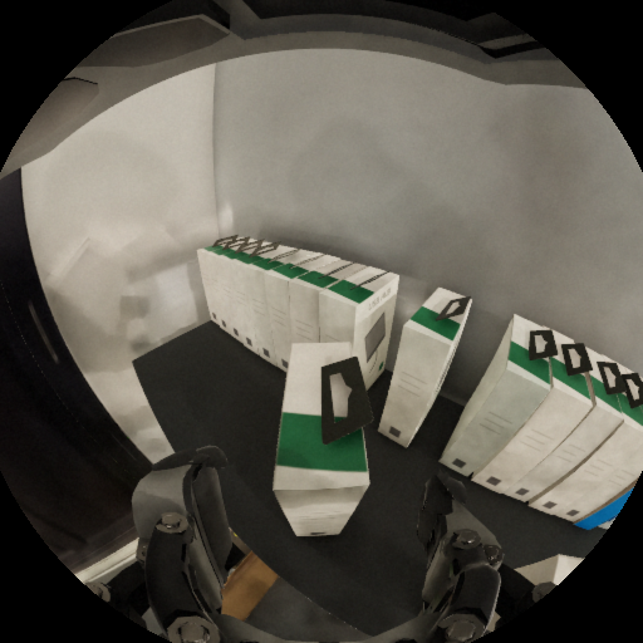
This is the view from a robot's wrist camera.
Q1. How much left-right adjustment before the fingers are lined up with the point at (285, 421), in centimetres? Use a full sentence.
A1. Taken left-right from the claw, the point at (285, 421) is located 2 cm left.

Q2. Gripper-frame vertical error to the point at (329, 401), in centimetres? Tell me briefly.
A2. Move the gripper 4 cm up.

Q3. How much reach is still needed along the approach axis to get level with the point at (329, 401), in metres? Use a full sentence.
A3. The forward offset of the point at (329, 401) from the gripper's fingertips along the approach axis is 0.03 m.

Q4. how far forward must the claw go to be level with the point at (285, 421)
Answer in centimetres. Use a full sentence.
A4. Along the tool axis, the point at (285, 421) sits beyond the tool tip by 2 cm.

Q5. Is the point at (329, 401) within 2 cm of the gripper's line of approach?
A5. No.

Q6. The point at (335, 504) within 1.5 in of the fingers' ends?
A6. Yes.

